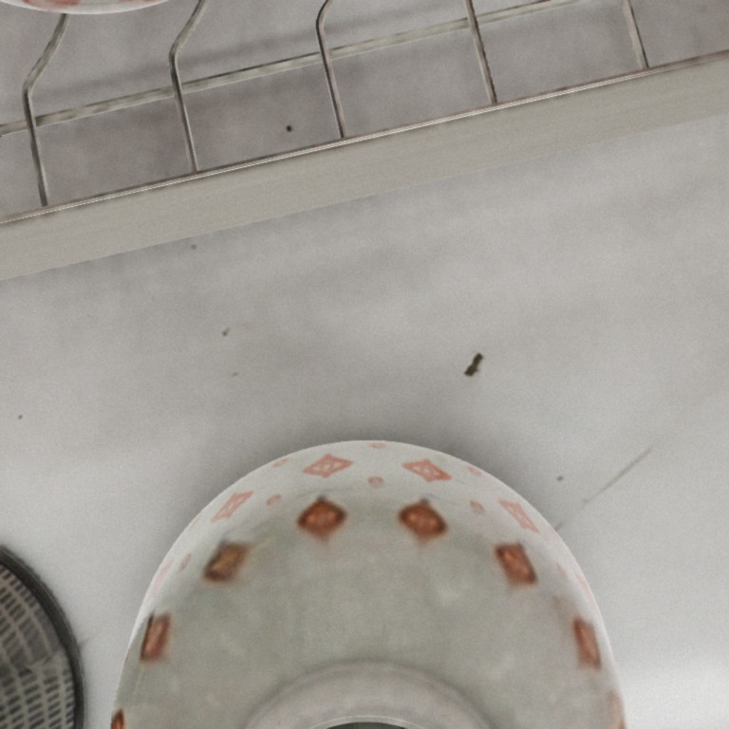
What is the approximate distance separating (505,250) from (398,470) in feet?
0.304

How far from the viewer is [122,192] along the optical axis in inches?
4.34

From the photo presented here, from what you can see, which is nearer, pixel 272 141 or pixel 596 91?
pixel 596 91

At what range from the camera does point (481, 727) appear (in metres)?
0.086

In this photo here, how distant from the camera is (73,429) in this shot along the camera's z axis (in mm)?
179

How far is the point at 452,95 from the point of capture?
0.601 ft

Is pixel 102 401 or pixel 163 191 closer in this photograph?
pixel 163 191

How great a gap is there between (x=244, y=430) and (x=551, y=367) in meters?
0.099

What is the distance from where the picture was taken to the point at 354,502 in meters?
0.106

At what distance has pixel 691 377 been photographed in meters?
0.176

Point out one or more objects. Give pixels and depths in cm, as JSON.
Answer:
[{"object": "silver metal dish rack", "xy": [500, 133], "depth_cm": 12.0}]

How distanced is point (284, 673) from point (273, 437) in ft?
0.308

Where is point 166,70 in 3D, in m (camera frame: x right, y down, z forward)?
(-0.065, -0.097, 0.186)

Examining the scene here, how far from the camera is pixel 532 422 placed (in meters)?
0.176

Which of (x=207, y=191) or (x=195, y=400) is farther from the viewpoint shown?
(x=195, y=400)

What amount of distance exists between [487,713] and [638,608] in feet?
0.354

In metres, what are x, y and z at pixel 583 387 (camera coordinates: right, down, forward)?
(0.069, 0.007, 0.176)

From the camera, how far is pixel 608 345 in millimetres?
177
